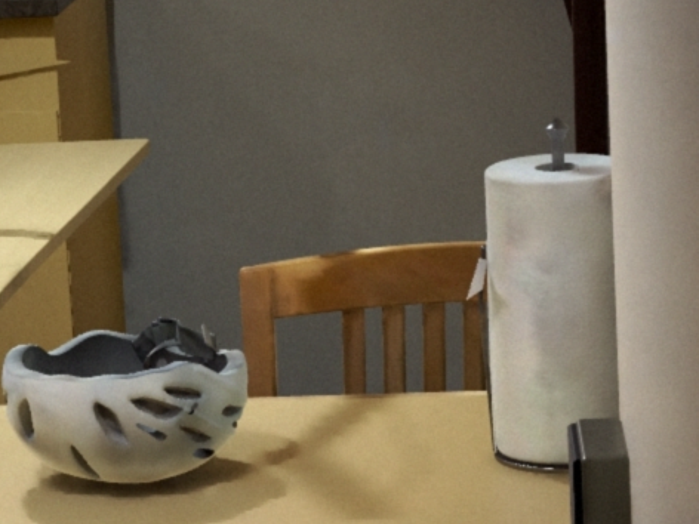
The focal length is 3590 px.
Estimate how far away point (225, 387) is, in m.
3.428
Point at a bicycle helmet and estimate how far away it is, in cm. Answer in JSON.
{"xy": [83, 397], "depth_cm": 336.2}
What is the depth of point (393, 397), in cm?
374.8
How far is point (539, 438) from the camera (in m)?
3.414
